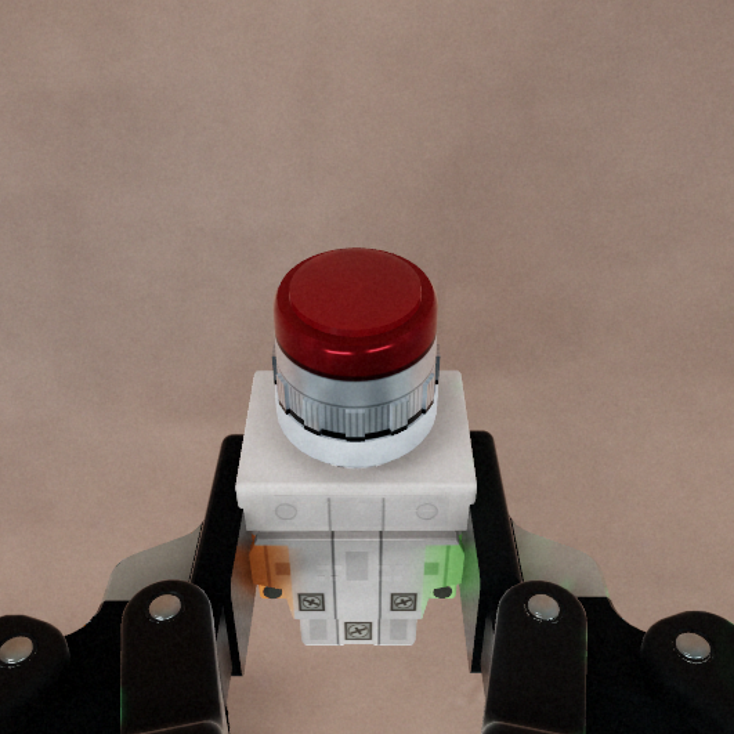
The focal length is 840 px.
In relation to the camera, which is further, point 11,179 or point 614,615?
point 11,179

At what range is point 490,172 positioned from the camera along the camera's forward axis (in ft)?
0.609

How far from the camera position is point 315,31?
171 millimetres

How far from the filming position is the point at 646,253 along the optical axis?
195 millimetres

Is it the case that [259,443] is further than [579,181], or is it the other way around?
[579,181]

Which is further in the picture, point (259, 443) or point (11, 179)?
point (11, 179)

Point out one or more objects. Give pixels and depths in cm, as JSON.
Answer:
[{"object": "electrical component", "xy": [396, 477], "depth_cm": 13.1}]

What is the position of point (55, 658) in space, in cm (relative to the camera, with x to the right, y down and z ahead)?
(-4.0, 3.7, 10.6)

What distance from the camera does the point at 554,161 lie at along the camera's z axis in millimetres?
184

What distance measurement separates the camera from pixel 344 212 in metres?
0.190

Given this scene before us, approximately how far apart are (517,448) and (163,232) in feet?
0.347

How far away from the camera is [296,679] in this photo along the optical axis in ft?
0.886

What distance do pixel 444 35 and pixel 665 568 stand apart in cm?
16.3

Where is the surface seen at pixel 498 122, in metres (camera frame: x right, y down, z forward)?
(0.028, -0.052, 0.180)

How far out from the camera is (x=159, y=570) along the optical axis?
12.5 cm

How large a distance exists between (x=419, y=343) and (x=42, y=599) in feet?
0.607

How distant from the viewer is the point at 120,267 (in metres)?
0.198
